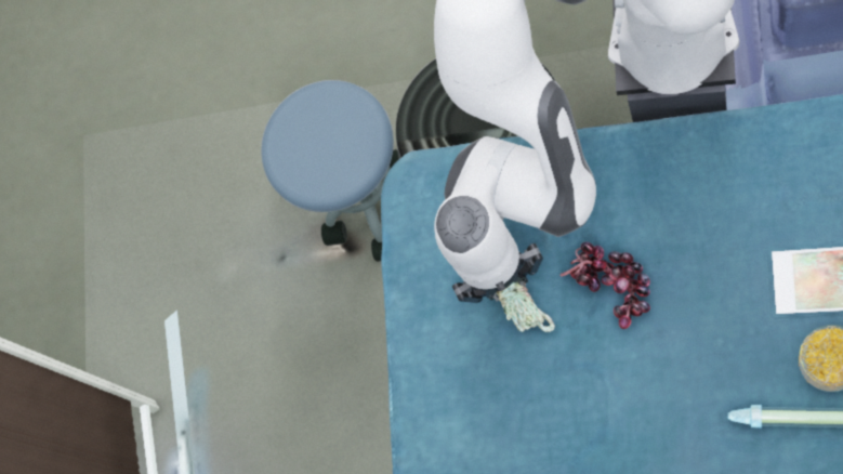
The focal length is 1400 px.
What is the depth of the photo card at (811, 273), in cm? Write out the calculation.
Real span ≈ 8.9 cm
Opposite edges: (810, 249), (814, 311)
Span in pixels = √((814 − 810)² + (311 − 249)²) = 62 px
Depth = focal length × real span / span in pixels = 1400 × 8.9 / 62 = 201.0 cm
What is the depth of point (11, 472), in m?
2.33
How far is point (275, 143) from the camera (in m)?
2.65
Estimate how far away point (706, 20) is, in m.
1.72
